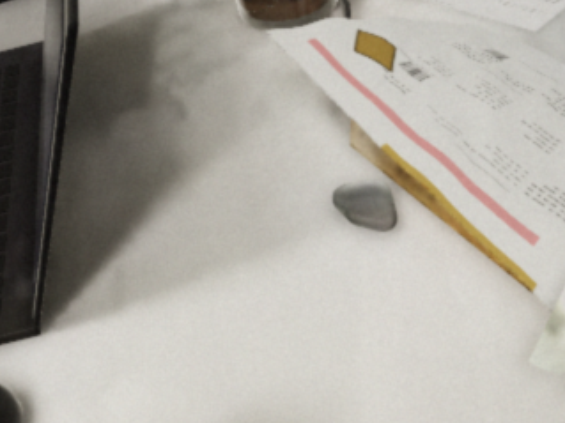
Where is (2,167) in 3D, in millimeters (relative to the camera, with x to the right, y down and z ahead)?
(-216, -34, 536)

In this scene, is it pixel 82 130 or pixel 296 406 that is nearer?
pixel 296 406

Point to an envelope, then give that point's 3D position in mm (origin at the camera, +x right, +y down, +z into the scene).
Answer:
[535, 211], at (144, 1, 400)

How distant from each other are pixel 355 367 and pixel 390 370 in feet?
0.065

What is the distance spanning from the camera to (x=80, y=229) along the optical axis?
49.3 cm

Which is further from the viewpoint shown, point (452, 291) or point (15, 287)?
point (15, 287)

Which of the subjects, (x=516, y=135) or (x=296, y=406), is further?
(x=516, y=135)

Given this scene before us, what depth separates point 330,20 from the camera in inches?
19.78

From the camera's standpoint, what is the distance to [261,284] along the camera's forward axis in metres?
0.437

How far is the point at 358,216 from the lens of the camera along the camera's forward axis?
44.9cm

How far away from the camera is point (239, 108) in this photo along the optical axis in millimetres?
557

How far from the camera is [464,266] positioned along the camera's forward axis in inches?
16.72

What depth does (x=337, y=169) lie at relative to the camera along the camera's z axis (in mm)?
496

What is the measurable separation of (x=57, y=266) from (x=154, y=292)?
7.9 centimetres

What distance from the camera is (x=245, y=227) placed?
0.472 m

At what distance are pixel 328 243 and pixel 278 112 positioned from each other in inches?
5.51

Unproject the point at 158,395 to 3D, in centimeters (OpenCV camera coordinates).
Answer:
(-7.2, 10.7, 39.4)

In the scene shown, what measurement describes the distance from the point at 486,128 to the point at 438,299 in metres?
0.112
